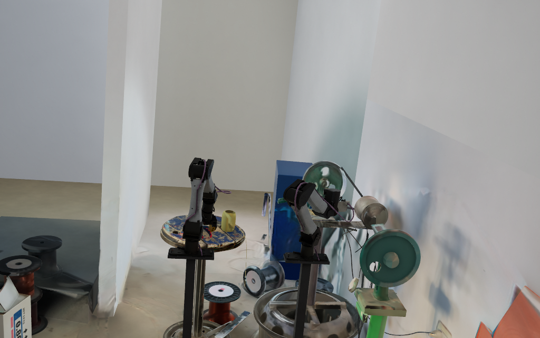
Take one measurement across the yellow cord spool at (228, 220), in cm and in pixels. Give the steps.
True span: about 11.8 cm
Opposite edges: (228, 210), (228, 231)
Span in the image = 231 - 210 = 21 px
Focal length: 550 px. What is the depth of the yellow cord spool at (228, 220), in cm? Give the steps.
Distance = focal length * true span / span in the image = 550 * 11.8 / 21 = 309.0 cm
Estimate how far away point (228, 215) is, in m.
2.923
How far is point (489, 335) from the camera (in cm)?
196.4
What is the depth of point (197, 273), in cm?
300.5
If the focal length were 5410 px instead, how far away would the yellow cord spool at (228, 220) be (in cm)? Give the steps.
Distance = focal length * true span / span in the image = 5410 * 11.8 / 21 = 3039.9 cm
